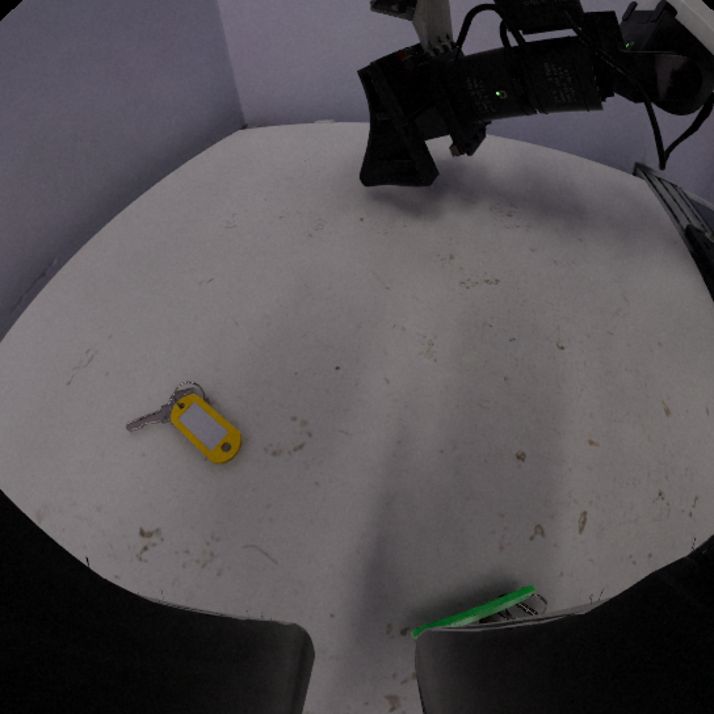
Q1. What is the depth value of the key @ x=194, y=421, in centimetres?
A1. Approximately 17.0 centimetres.

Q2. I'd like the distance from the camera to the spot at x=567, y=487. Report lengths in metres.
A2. It's about 0.135 metres away.

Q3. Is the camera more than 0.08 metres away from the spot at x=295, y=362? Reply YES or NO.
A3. YES.

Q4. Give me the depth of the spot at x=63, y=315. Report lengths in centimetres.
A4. Depth: 25.8 centimetres.

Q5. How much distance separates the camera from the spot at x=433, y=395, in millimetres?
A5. It's roughly 173 millimetres from the lens.

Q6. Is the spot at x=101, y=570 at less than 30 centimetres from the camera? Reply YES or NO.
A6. YES.

